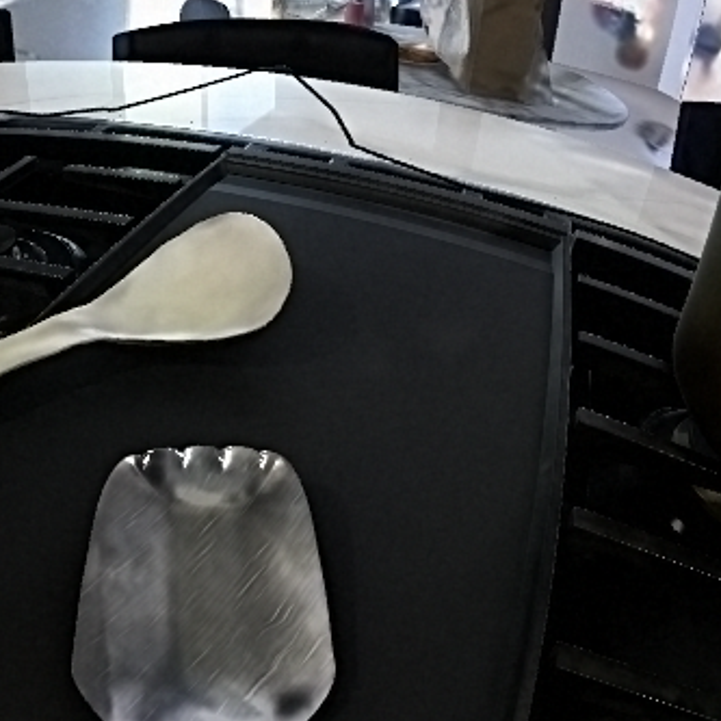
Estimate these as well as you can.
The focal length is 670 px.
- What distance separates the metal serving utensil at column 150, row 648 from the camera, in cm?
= 16.6
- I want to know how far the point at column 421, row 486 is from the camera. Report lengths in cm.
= 23.6
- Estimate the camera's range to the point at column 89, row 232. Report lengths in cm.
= 35.5
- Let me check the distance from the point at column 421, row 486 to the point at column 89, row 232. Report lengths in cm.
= 24.1
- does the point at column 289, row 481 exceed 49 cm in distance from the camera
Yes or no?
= no
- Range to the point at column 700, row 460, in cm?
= 26.4
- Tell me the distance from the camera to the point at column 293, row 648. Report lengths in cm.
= 17.1
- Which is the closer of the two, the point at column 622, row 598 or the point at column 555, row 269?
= point at column 622, row 598
